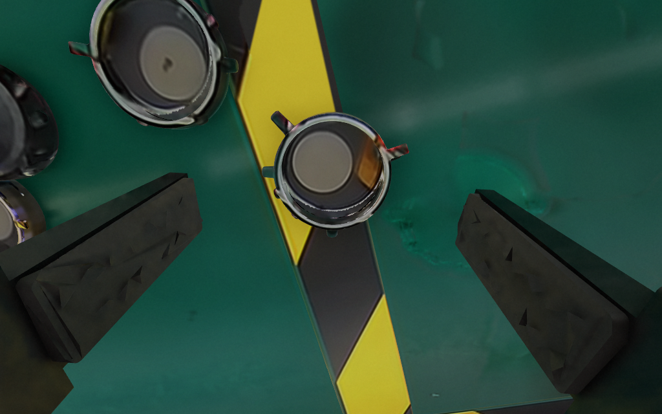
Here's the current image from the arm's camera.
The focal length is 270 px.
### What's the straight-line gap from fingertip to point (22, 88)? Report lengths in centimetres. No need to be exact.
About 13 cm

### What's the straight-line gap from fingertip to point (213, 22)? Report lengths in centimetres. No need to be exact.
About 8 cm

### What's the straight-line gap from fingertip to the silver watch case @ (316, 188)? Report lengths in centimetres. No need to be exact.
About 5 cm

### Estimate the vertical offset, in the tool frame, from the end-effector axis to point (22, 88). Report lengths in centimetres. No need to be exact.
Up 3 cm

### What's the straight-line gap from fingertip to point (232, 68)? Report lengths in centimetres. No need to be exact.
About 7 cm

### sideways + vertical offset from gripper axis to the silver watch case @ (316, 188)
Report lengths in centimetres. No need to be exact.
Left 1 cm; down 1 cm

